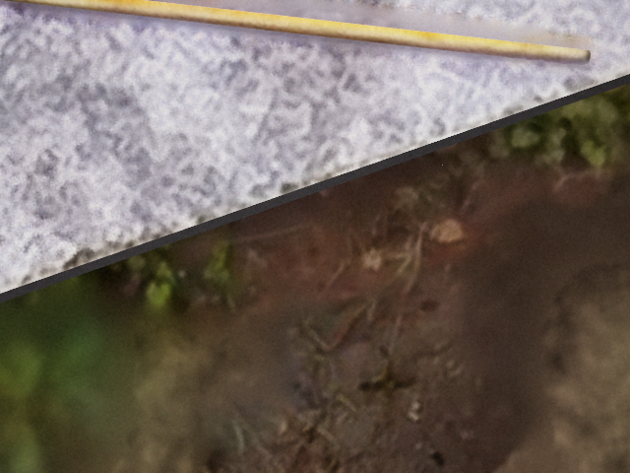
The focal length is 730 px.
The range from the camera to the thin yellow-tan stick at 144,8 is 26.9 centimeters.
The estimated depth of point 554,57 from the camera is 26.4 centimeters.
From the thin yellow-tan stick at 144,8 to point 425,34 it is 10.4 centimeters.
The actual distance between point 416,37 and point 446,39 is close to 1.1 centimeters.
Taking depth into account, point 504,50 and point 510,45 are 0.3 centimeters apart.
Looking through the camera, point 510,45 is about 26.4 centimeters away.
